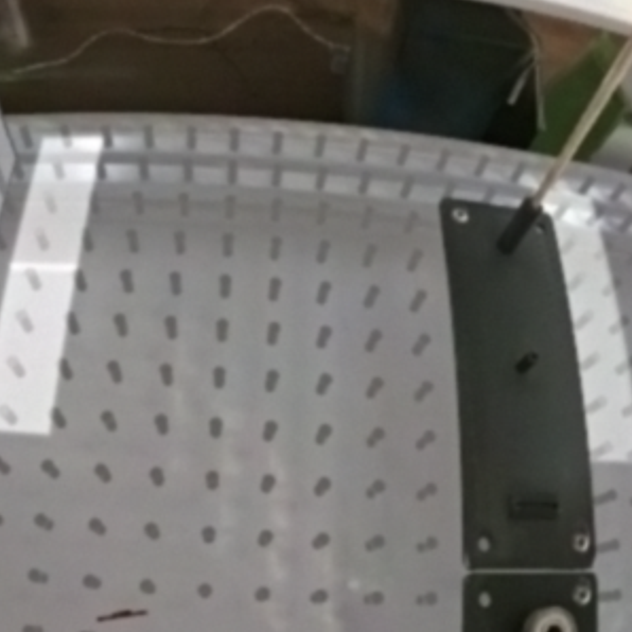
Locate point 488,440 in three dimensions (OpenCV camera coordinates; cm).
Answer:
(8.3, 5.6, 30.4)

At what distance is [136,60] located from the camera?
1.443 metres

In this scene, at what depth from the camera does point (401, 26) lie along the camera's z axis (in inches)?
36.31

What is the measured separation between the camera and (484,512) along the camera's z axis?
0.288m

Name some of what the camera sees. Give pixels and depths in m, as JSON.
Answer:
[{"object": "thin wooden stick", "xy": [563, 158], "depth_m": 0.283}, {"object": "dark rectangular plate", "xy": [522, 476], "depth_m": 0.299}]

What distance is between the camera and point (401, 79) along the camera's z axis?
985mm

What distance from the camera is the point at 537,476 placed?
11.81 inches

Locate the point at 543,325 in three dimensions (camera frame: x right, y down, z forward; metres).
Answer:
(0.121, 0.002, 0.338)

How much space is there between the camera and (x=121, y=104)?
137.1 cm

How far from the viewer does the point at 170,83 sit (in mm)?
1417

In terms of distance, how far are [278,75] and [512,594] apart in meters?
1.386

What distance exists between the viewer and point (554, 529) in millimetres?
289
